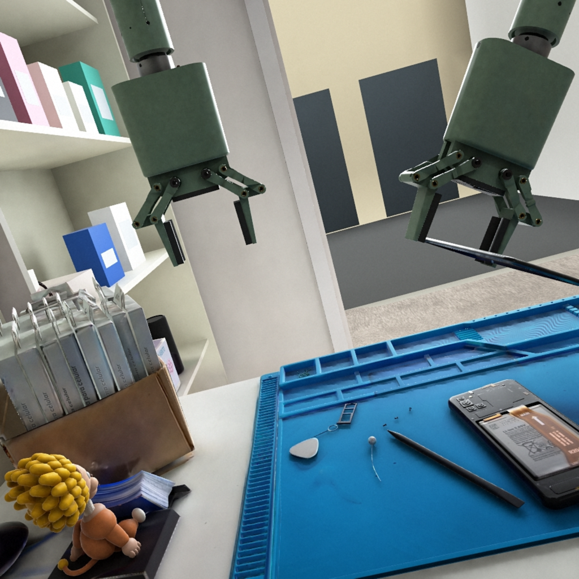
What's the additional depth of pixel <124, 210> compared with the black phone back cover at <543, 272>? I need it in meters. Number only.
0.930
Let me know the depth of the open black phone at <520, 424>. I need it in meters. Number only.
0.415
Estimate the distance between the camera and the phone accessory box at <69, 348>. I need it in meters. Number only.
0.448
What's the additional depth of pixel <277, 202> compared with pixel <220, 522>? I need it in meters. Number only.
1.148
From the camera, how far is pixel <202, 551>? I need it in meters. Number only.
0.388
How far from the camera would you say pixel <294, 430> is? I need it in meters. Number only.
0.518
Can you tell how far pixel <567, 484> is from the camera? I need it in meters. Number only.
0.339
